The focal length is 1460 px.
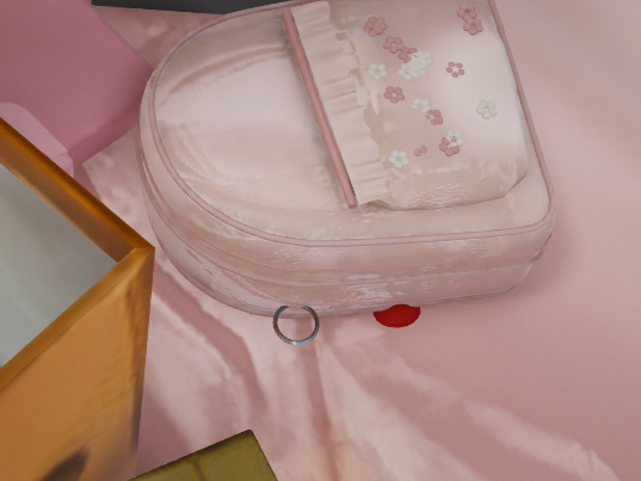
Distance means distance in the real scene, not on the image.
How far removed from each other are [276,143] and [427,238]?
0.158 ft

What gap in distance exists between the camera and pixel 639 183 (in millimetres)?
466

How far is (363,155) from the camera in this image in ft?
1.279

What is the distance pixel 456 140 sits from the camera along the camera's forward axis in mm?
398

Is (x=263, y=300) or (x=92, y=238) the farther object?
(x=263, y=300)

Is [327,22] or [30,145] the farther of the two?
[327,22]

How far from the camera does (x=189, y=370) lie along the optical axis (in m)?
0.409

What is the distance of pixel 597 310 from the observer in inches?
17.30

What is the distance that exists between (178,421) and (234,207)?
0.205ft

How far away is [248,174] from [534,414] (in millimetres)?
109

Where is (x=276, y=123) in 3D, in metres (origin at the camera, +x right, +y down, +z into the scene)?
(-0.012, -0.032, 0.399)

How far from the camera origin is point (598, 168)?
46.6 centimetres

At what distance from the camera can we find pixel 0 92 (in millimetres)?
426

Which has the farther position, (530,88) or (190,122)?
(530,88)

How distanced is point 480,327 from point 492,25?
0.289 ft

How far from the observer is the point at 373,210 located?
391 mm

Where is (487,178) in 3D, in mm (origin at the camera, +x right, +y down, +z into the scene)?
(45, -17, 397)
